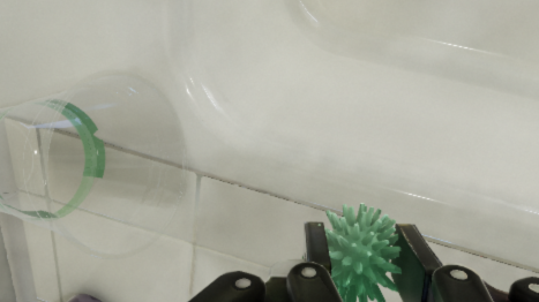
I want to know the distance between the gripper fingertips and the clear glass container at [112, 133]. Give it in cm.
16.9 centimetres
